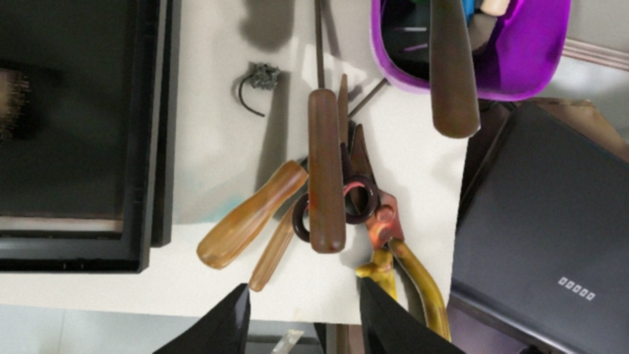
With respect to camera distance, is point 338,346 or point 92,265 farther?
point 338,346

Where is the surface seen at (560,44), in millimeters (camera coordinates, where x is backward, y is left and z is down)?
(-181, -153, -82)

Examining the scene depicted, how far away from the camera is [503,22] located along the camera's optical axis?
22.1 cm

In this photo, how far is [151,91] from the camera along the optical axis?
161mm

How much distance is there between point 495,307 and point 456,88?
11.41 inches

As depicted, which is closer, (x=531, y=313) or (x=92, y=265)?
(x=92, y=265)

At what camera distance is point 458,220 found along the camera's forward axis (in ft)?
1.028

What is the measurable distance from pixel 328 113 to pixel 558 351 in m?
0.473

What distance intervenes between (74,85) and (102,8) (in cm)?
4.9

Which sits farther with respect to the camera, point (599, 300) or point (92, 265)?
point (599, 300)

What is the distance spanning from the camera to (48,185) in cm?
16.5

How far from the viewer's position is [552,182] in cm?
31.8

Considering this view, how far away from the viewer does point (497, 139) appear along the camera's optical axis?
12.67 inches

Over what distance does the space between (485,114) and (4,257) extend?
478 millimetres

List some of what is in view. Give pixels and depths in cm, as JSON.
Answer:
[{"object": "wooden-handled screwdriver", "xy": [275, 250], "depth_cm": 22.6}]

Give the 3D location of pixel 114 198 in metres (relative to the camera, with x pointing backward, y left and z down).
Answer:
(-0.171, 0.117, 0.012)

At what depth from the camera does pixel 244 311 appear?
10.0cm

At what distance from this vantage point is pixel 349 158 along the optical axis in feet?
0.761
